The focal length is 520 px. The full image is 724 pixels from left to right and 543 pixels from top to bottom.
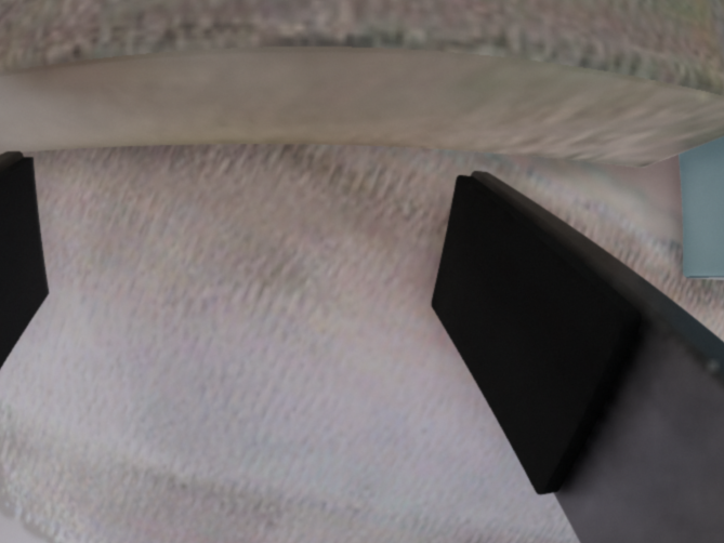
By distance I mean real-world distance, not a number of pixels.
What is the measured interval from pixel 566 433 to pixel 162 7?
2.94 inches

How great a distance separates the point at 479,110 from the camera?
0.268 feet

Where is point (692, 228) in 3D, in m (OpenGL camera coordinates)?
(0.080, 0.010, -0.108)

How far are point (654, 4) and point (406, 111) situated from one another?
1.77 inches

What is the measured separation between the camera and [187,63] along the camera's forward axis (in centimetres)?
6.3

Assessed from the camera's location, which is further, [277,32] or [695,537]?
[277,32]

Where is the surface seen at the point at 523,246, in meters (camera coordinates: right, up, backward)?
(0.023, 0.004, -0.072)

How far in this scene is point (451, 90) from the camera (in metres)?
0.073

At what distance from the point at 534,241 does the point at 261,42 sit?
0.044m

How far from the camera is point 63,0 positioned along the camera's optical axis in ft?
0.188

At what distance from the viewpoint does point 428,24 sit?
6.0cm

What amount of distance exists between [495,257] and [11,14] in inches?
3.30

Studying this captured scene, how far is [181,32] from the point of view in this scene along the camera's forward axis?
0.058 m

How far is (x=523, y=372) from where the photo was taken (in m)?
0.070

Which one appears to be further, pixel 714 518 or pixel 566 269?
pixel 566 269

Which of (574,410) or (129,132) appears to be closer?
(574,410)

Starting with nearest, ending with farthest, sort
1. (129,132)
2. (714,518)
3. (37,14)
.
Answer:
1. (714,518)
2. (37,14)
3. (129,132)

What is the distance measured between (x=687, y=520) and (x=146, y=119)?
0.100 meters

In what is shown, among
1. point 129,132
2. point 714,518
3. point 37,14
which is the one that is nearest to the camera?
point 714,518

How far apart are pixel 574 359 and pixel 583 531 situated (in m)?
0.022

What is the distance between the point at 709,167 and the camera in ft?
0.327

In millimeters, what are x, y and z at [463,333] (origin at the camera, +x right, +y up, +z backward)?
(18, -11, -90)

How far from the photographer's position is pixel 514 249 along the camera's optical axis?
0.243 feet
